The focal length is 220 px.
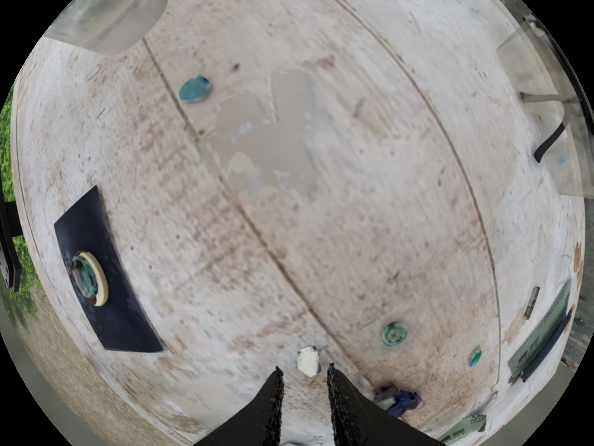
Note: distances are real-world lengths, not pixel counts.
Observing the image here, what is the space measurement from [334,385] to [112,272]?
0.464 feet

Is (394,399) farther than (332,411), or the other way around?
(394,399)

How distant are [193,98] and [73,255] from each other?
14.4cm

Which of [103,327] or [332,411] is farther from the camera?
[103,327]

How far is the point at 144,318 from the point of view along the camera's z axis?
104 millimetres

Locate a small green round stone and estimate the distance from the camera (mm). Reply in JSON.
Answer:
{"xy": [393, 334], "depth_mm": 101}

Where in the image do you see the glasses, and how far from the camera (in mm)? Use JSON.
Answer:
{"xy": [534, 154], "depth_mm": 86}

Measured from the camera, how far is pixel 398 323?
0.10 m

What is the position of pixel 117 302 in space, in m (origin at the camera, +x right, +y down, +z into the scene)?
(-0.119, 0.052, 0.103)

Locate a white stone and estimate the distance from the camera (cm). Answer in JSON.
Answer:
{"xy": [304, 357], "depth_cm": 10.3}

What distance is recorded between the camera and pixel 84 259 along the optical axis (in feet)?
0.30

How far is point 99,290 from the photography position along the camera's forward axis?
9.6 centimetres

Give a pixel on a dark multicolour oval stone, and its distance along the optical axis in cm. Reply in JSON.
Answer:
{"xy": [87, 279], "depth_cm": 9.0}

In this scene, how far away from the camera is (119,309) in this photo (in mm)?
103

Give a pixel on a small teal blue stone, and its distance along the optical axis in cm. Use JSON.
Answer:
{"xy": [196, 86], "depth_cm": 8.4}

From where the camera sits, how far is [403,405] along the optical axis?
0.11 metres

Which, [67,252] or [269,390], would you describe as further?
[67,252]

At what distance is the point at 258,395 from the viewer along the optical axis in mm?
66

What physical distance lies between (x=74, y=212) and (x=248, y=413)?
15.8 cm

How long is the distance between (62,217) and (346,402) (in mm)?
207

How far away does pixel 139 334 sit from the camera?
4.13 inches

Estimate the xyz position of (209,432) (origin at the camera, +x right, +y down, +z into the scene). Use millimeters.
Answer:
(-80, 191, 121)
